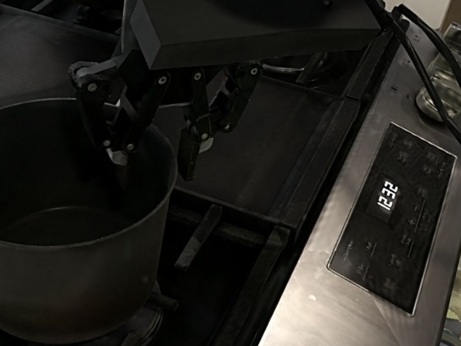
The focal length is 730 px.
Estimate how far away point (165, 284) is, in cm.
63.7
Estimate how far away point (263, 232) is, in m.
0.693
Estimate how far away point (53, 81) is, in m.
0.813
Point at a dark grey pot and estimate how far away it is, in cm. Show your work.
Position in the image: (38, 168)
Edges: (20, 338), (69, 98)
Apparent size = √((69 - 20)² + (338 - 98)²) = 245 px
Real size ≈ 18.9 cm
Distance from the camera = focal length · real size / apparent size = 730 · 18.9 / 245 = 56.3 cm
